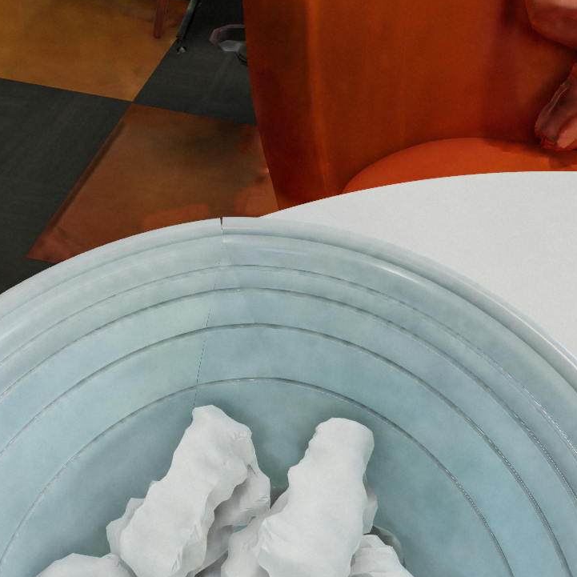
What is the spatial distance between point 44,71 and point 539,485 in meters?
1.98

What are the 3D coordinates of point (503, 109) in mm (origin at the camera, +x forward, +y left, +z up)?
(906, -321, 267)

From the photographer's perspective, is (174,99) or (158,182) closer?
(158,182)

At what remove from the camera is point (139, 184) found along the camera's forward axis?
1.48 metres

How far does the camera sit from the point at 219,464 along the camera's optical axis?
3.45 inches

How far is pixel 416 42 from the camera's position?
80.1cm

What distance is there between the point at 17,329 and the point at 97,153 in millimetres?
1588

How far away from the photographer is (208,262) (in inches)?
3.39

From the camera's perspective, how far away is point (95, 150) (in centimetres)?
156.1

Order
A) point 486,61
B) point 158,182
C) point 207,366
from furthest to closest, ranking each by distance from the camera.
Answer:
point 158,182 > point 486,61 > point 207,366

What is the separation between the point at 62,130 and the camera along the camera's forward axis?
63.33 inches

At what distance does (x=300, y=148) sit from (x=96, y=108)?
112.9 centimetres

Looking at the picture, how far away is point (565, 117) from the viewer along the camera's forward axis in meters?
0.88

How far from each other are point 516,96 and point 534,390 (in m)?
0.93

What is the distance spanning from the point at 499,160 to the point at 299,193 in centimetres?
31.5

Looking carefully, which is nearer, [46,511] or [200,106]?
[46,511]

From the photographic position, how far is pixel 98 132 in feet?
5.29

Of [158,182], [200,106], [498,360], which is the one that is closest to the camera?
[498,360]

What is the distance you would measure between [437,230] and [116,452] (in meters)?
0.28

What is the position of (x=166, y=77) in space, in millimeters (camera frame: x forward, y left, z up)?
(1796, 360, 624)

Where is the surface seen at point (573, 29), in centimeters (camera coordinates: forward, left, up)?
(78.9, -36.7, 33.4)

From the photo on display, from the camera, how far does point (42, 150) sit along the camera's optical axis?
1551 mm

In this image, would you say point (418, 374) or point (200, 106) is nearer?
point (418, 374)
